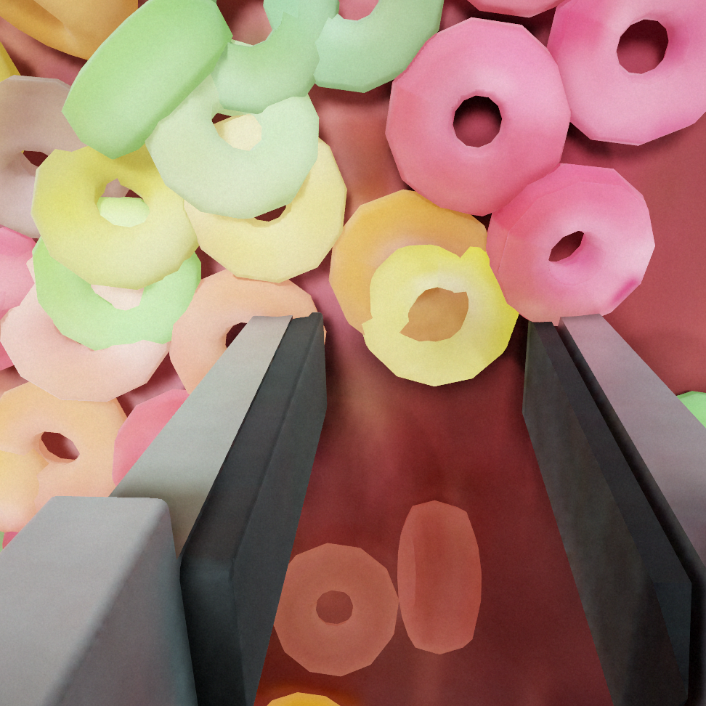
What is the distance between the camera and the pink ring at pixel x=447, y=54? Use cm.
7 cm
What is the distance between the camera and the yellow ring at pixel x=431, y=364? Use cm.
8 cm
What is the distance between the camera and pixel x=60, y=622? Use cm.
3 cm
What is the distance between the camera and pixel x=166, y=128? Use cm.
6 cm
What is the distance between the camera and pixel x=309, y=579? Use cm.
9 cm
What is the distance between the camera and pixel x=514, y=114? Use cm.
7 cm
